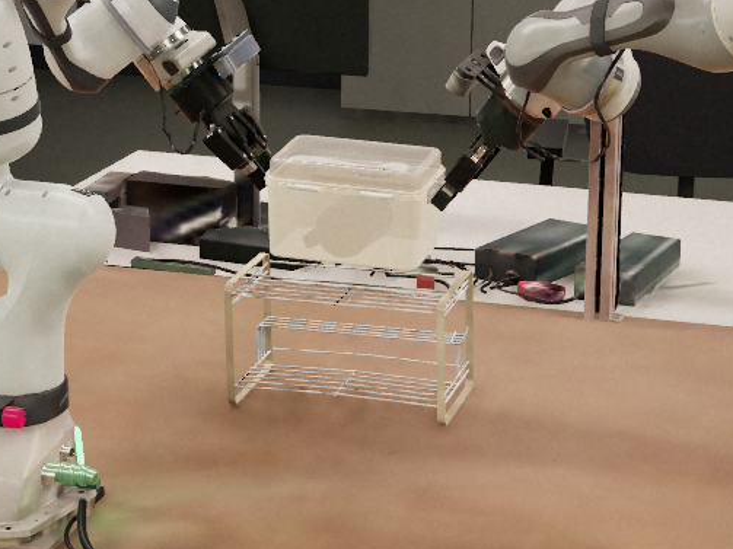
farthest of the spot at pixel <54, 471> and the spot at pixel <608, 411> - the spot at pixel <608, 411>
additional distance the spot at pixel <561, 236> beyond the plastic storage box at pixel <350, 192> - 2.6 ft
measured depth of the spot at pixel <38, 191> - 9.2 ft
